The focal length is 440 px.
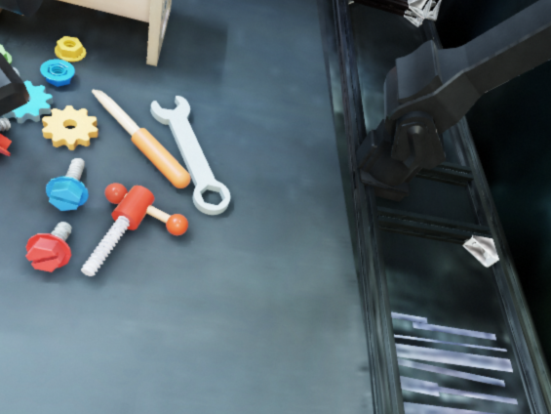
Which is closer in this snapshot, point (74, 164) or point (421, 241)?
point (74, 164)

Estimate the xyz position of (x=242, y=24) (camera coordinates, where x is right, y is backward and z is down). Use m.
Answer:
(-0.049, -0.649, -0.271)

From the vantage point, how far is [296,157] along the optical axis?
0.531 meters

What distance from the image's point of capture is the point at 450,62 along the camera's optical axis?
412 mm

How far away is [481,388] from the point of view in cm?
43.3

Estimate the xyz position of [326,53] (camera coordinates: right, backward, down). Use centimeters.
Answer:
(7.7, -67.2, -23.5)

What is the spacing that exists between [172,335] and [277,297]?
4.12 inches

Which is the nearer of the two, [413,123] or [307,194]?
[413,123]

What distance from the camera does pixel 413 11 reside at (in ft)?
2.584

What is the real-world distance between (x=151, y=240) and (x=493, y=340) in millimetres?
369

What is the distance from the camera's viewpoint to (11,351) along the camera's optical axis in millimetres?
332

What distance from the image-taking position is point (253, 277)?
0.426 metres

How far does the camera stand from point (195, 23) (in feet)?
2.028

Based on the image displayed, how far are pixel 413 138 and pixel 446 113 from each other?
0.118 ft

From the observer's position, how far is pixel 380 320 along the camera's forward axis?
0.426 meters

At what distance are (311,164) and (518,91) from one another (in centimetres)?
32.2

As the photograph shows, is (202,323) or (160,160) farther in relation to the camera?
(160,160)
